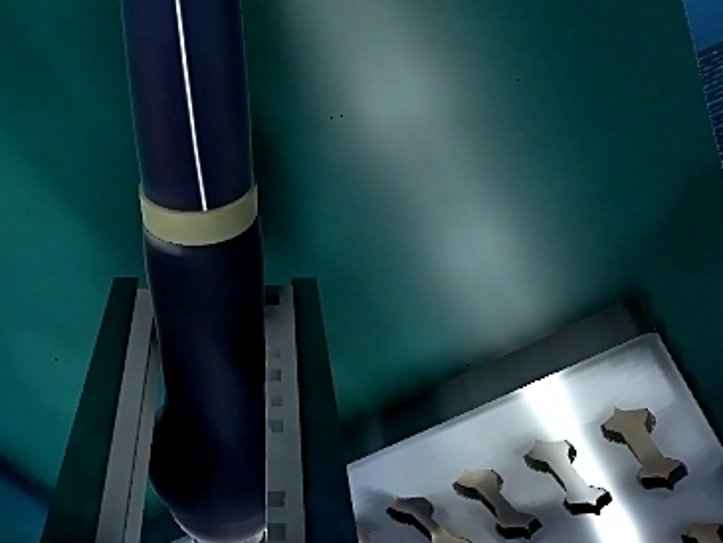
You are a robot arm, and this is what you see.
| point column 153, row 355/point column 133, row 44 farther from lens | Point column 153, row 355. |
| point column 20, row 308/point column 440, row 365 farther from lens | Point column 440, row 365. |
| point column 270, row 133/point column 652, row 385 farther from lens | Point column 652, row 385. |
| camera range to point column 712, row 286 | 6 inches. |
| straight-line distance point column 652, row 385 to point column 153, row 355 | 3 inches. |
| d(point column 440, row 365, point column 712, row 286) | 2 inches. |
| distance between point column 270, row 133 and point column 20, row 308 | 2 inches. |
